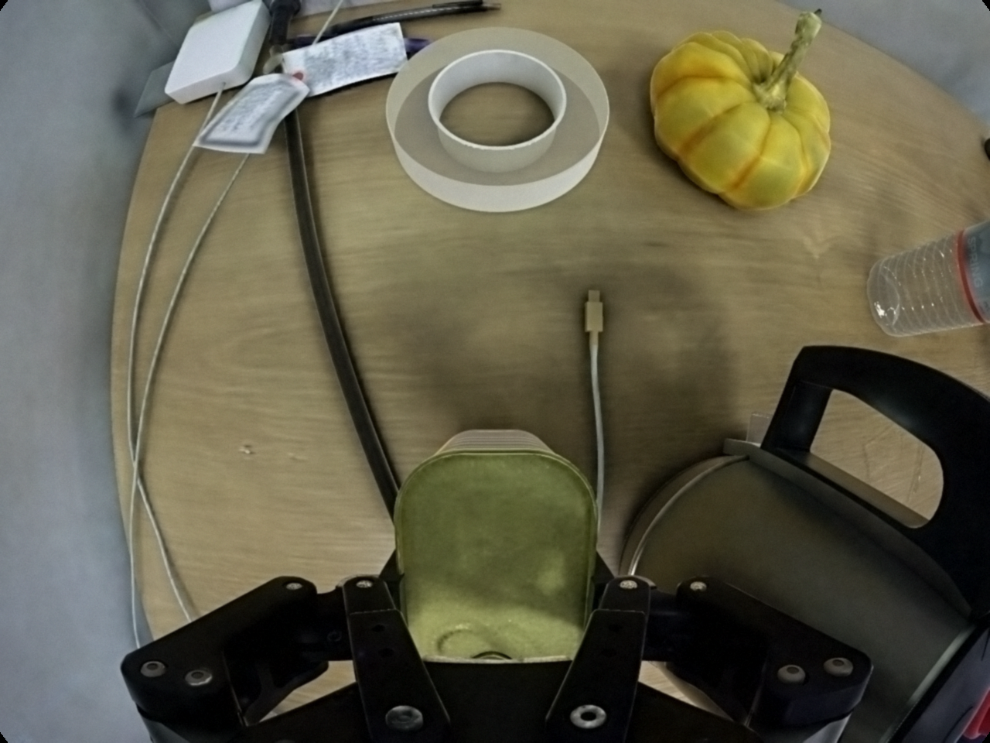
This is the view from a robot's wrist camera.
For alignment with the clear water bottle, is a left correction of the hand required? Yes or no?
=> No.
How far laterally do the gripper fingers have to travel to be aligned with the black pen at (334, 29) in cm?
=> 12.4 cm left.
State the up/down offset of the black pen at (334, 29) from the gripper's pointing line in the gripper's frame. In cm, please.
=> 33.6 cm up.
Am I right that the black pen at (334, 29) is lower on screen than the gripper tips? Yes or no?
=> No.
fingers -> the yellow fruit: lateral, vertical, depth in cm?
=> 11.8 cm right, 20.8 cm up and 2.5 cm forward.
